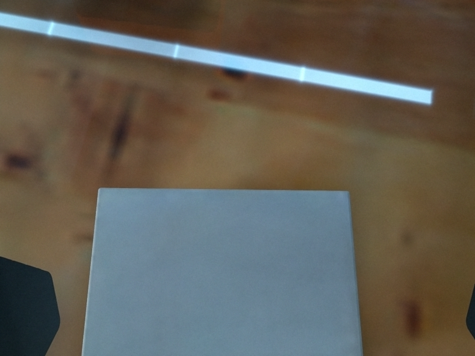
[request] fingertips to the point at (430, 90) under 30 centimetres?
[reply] Yes.
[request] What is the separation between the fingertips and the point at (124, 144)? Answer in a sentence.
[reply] The point at (124, 144) is located 11.0 centimetres from the end effector's fingertips.
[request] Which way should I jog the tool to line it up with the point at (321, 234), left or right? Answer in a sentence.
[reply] To grasp the point at (321, 234), the jaws have to slide right.
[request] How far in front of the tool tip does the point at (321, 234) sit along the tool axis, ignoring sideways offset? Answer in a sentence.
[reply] Only counting the approach direction, the point at (321, 234) is forward of the fingertip plane by 2.4 centimetres.
